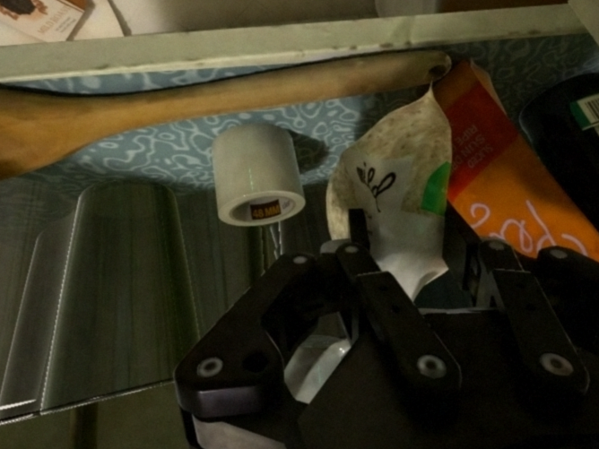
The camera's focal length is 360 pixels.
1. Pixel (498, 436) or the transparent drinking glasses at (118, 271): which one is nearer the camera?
Pretty sure it's pixel (498, 436).
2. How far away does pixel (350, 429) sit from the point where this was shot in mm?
That's 71 millimetres.
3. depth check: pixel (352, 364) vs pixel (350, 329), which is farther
That would be pixel (350, 329).
